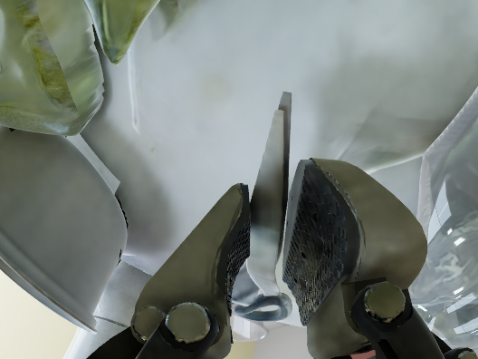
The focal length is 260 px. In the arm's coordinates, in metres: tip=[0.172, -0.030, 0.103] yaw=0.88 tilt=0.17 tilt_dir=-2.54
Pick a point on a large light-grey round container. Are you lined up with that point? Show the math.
Large light-grey round container: pixel (42, 225)
Where the gripper would land: (281, 99)
Gap right in the picture ≈ -0.156 m
Gap up in the picture ≈ -0.060 m
Picture right, in the arm's axes = (cos(yaw), sin(yaw)) = (cos(0.88), sin(0.88)) = (0.637, 0.771)
Picture up, in the arm's axes = (-sin(yaw), cos(yaw)) = (-0.771, 0.637)
Move = gap right × picture right + gap up × picture up = -0.156 × (0.637, 0.771) + (-0.060) × (-0.771, 0.637) = (-0.053, -0.158) m
Goal = tip + move = (0.172, -0.030) + (-0.053, -0.158) = (0.119, -0.188) m
Length of the move = √((-0.053)² + (-0.158)²) = 0.167 m
Lined up (within 0.02 m)? 0.167 ≥ 0.02, so no
